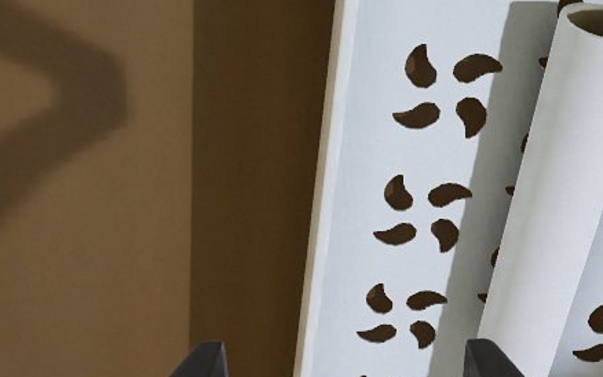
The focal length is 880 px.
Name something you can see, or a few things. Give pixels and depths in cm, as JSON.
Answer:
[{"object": "white rod", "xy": [534, 297], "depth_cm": 17.7}]

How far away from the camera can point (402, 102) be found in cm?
17.2

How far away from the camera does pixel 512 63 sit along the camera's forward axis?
166 mm

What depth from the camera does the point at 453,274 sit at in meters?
0.195

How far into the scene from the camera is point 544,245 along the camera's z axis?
0.558 ft

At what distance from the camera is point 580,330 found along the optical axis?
0.668ft

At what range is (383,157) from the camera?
0.179 meters

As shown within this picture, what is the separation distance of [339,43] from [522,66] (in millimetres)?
49

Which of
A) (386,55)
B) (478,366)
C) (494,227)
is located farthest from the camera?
(494,227)

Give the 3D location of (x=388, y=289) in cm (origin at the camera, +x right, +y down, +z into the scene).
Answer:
(2.0, 2.3, 19.9)

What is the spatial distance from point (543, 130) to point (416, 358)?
0.074 meters

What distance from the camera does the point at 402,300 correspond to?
0.657 feet

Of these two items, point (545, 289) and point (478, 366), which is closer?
point (478, 366)

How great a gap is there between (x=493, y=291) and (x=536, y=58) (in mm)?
50

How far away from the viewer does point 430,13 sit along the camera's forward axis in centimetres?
16.1

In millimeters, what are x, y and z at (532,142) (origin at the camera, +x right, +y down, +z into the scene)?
(43, -9, 165)

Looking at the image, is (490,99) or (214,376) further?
(490,99)

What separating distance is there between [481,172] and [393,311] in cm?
4.2
